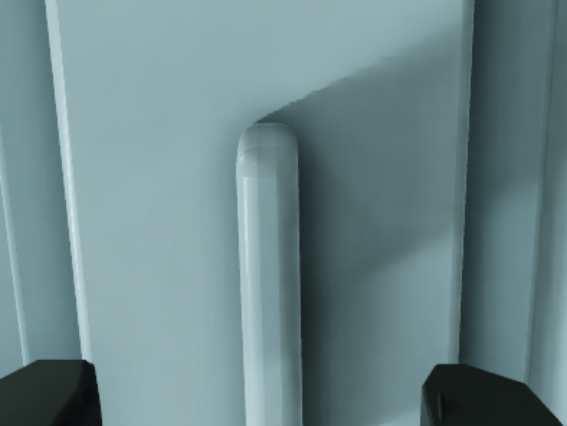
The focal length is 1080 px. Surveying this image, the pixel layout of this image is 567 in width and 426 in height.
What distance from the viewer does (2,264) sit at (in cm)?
14.4

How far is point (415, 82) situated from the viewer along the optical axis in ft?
0.412

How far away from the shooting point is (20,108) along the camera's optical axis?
5.18 inches

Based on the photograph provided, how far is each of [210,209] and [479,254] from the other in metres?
0.036

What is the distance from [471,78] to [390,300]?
30 millimetres

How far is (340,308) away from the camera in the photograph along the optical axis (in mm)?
138

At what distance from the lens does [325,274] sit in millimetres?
136

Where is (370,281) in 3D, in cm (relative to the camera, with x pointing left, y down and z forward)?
(-1.1, 0.9, 13.7)

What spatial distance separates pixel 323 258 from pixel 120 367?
31mm

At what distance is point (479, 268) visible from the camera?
0.462ft

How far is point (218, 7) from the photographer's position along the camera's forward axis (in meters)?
0.122

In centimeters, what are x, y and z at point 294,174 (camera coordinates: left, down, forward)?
(-0.1, -0.4, 11.9)

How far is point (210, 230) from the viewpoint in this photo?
0.134m

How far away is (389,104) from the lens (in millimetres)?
127

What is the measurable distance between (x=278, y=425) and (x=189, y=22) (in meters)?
0.049

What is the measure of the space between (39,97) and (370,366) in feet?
0.178

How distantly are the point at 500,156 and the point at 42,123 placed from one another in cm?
5.7

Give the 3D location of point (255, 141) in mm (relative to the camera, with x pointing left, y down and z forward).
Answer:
(3, -8, 121)
